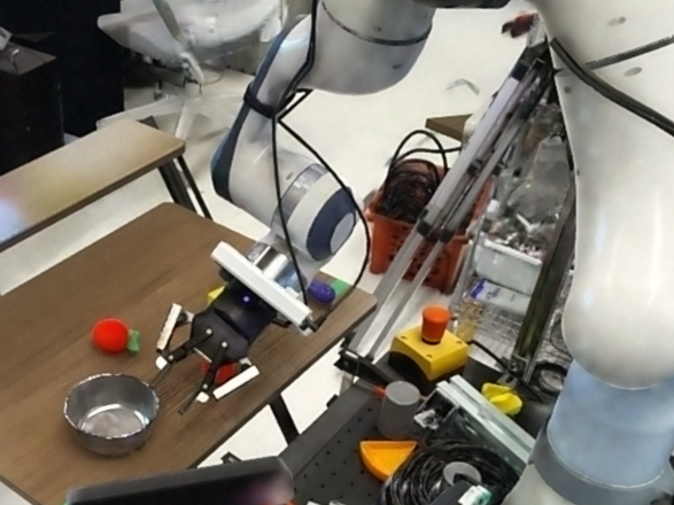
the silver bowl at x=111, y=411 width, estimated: 0.114 meters
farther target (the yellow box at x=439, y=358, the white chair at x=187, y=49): The white chair
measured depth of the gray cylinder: 1.097 meters
